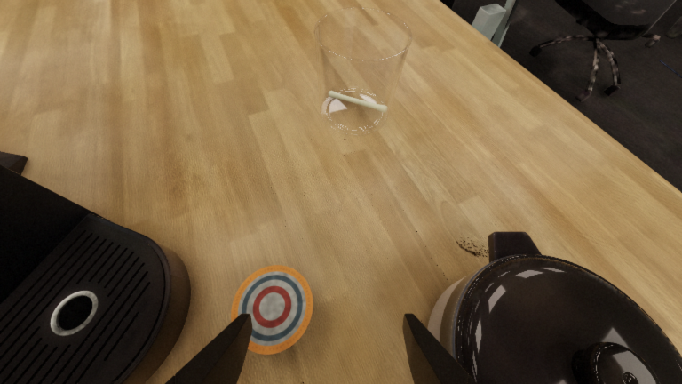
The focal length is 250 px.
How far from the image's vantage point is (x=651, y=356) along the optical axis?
0.122 meters

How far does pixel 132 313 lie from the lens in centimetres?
16.1

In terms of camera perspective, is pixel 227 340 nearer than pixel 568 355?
Yes

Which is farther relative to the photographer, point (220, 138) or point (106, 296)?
point (220, 138)

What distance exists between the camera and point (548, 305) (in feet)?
0.436

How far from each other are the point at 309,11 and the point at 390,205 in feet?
1.263

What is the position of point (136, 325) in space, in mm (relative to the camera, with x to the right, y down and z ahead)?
(-131, 86, 158)

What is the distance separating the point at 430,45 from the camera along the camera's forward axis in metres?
0.384

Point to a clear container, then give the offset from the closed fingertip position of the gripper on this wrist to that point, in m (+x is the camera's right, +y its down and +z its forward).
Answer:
(358, 71), offset (0.021, -0.164, 0.095)

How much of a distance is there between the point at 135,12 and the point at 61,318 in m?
0.463

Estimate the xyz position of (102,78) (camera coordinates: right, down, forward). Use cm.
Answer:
(-30.9, -14.7, 31.9)

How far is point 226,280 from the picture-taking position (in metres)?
0.203

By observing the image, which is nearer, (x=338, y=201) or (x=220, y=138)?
(x=338, y=201)

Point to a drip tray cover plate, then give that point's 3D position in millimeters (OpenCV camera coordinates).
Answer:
(30, 343), at (-190, 93, 151)

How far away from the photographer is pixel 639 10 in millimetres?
1121

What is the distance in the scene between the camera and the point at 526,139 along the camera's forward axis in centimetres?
29.3

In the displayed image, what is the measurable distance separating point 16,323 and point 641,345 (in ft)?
1.179

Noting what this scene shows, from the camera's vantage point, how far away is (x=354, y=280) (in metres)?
0.206

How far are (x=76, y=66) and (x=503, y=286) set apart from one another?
533 millimetres
